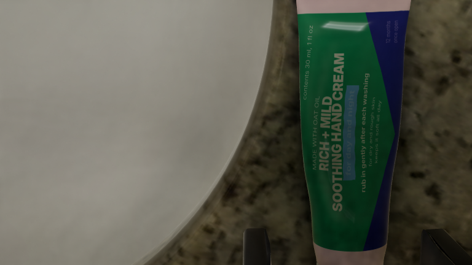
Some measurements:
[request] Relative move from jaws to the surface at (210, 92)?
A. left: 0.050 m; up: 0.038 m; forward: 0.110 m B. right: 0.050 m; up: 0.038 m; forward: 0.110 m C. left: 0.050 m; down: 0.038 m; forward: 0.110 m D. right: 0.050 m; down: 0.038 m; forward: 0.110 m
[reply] A.
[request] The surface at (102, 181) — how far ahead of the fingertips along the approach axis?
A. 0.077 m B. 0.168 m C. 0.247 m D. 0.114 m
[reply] D.
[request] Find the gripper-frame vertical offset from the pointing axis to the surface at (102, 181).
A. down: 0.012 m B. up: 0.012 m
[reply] A.
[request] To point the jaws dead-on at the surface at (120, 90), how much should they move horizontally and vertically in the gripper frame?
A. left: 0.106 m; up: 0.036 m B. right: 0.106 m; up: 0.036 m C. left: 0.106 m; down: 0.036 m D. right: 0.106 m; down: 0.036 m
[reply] A.
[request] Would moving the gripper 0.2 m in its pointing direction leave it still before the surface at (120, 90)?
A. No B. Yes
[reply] A.
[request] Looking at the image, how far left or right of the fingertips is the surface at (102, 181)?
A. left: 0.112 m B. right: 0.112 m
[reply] A.
